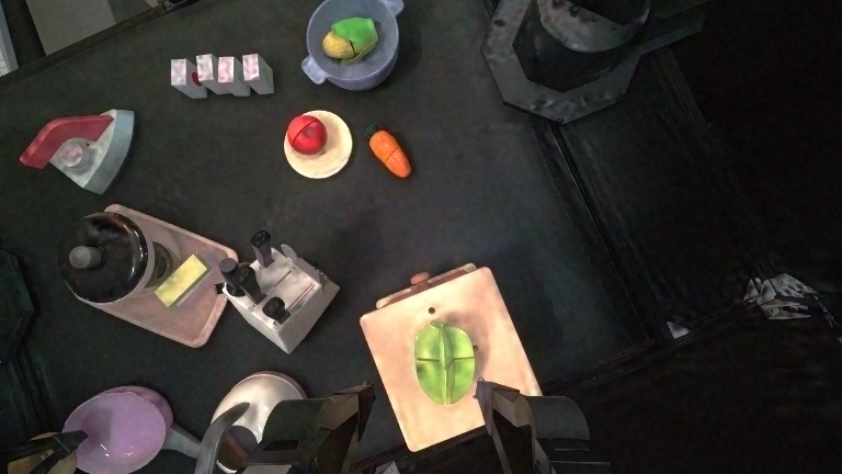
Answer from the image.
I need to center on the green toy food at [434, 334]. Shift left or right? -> right
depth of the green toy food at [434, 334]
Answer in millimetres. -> around 259 mm
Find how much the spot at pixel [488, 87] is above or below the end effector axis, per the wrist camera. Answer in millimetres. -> 339 mm up
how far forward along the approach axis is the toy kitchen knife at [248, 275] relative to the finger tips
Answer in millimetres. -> around 55 mm
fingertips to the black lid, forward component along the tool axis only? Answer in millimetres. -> around 157 mm
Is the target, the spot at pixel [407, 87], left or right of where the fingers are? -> left
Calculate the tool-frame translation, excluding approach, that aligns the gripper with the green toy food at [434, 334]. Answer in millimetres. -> 10 mm to the right, 17 mm up
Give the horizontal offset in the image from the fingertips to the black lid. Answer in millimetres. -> 390 mm to the left
